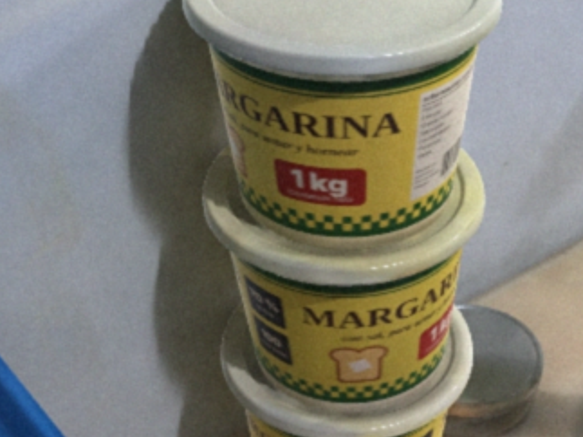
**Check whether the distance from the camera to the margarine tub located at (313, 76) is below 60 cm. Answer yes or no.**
yes

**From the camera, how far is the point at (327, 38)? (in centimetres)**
around 45.9 cm

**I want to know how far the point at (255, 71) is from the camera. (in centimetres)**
around 46.9 cm

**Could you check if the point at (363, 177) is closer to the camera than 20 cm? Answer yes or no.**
no

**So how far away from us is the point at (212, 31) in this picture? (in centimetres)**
around 46.4 cm

